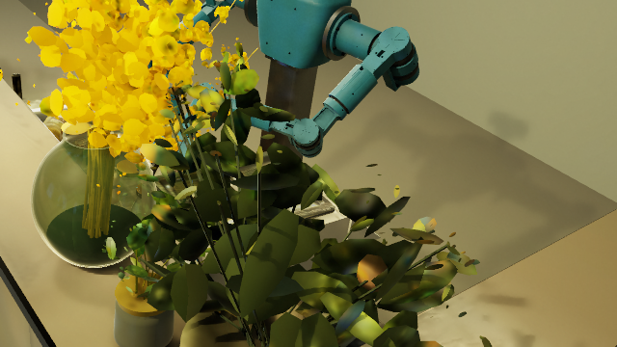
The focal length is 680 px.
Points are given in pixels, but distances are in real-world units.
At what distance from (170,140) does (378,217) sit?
42.7 centimetres

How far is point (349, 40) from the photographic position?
2.06 m

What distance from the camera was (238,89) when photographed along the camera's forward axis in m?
0.88

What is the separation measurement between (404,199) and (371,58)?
115.1cm

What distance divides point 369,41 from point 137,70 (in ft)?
3.61

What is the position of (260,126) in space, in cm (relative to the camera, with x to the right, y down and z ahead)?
(-13.2, -12.9, 186.7)

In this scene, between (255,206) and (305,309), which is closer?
(255,206)

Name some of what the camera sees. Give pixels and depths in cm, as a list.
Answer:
- dark green leafy plant (362,265): 82.9 cm
- yellow flowers (100,67): 107.7 cm

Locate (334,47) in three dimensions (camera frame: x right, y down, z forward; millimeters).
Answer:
(79, -391, 2099)

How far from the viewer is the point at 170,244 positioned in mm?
1018

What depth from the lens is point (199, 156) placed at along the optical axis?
3.452 ft

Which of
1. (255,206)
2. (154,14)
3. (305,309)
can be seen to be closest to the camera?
(255,206)

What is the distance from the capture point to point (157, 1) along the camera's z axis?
3.650ft

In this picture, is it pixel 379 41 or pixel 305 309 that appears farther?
pixel 379 41

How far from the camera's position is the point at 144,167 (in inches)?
46.72

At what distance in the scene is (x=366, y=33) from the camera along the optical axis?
6.696 ft

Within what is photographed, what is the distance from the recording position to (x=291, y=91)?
7.434ft

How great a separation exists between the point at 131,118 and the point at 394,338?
58.8 centimetres
